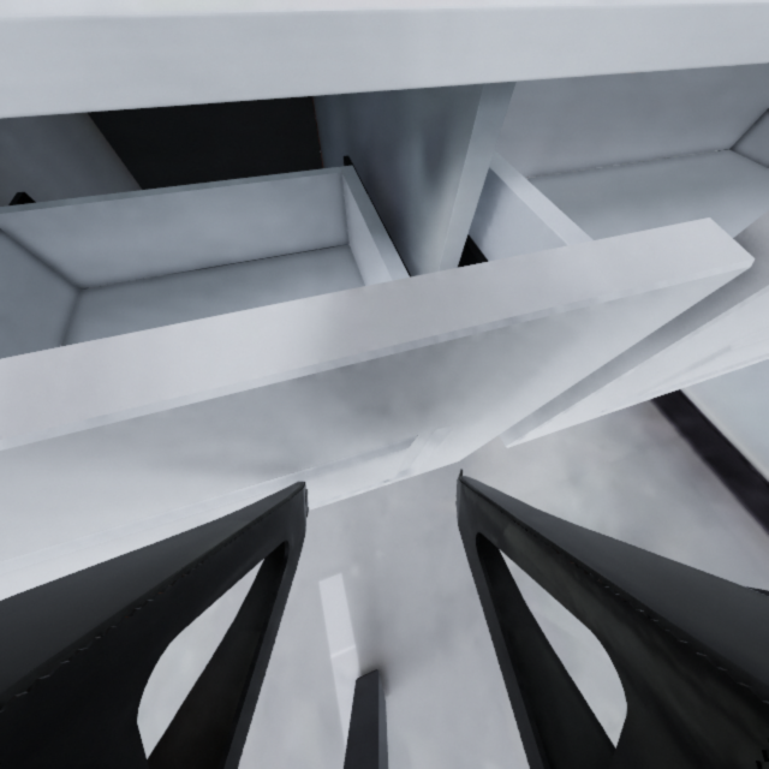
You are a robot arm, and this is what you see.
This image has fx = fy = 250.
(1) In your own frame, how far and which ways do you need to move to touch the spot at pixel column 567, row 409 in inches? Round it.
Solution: right: 3 inches, up: 1 inch, forward: 2 inches
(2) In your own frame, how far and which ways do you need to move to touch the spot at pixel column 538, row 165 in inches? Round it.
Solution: right: 8 inches, up: 10 inches, forward: 12 inches
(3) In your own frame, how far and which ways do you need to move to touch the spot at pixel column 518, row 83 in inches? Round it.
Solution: right: 5 inches, up: 11 inches, forward: 9 inches
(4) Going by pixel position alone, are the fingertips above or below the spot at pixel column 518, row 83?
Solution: below
